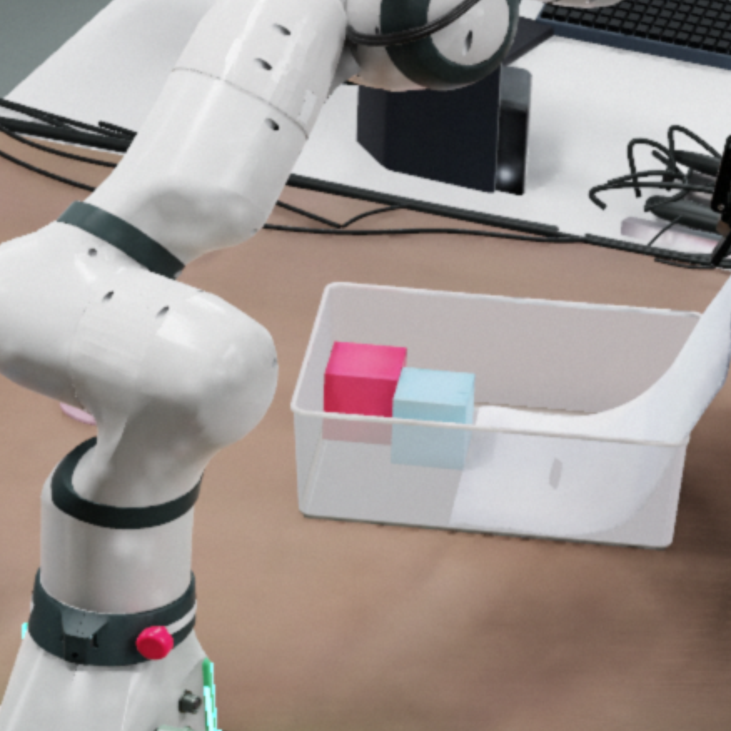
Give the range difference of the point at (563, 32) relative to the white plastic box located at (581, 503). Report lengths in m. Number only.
0.94
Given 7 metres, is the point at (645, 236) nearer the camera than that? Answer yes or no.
Yes.
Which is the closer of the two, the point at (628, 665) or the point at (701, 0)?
point at (628, 665)
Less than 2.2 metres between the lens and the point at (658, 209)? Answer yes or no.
No.
